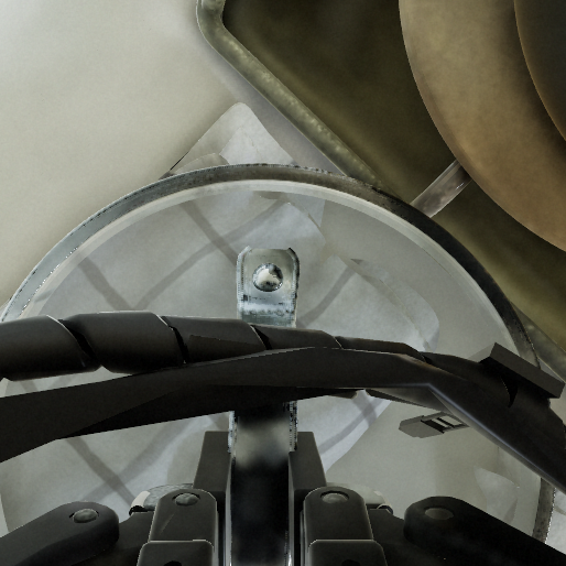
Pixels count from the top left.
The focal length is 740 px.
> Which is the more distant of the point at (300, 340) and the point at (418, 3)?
The point at (418, 3)
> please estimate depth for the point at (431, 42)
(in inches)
Around 8.6 inches
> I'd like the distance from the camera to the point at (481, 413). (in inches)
Around 5.2 inches
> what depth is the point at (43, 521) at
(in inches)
Around 5.2 inches
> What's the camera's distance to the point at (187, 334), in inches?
Around 4.8 inches
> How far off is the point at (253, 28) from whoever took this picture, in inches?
Around 10.3 inches
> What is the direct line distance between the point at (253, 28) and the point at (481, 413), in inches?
Around 7.0 inches
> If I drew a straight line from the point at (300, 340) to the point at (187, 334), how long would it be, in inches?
Around 0.8 inches
